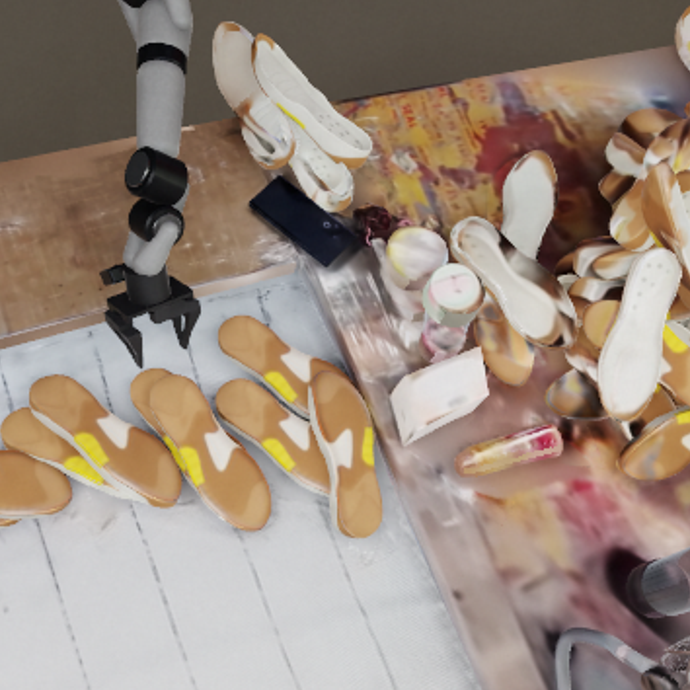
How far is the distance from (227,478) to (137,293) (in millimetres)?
303

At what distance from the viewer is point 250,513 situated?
132.5 centimetres

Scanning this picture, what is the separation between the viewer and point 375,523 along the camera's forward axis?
1358mm

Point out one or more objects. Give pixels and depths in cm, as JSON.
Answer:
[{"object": "shoe sole", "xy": [213, 453], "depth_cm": 133.0}]

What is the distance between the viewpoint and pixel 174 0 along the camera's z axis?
120.0 cm

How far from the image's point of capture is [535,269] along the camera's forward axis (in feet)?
4.743

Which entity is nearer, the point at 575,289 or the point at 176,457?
the point at 176,457

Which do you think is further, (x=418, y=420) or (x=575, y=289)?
(x=575, y=289)

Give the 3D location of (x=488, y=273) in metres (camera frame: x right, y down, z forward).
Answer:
(0.233, -0.115, 1.456)

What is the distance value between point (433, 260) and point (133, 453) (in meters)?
0.543

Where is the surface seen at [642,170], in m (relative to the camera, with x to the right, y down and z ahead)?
(0.490, -0.286, 1.476)

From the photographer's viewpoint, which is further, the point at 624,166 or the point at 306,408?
the point at 624,166

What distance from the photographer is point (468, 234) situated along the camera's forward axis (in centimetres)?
148.1

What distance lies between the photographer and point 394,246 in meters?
1.419

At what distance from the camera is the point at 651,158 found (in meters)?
1.474

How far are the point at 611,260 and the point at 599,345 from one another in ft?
0.461

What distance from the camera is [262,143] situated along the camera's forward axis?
1.525m

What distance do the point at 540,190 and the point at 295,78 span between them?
1.547 feet
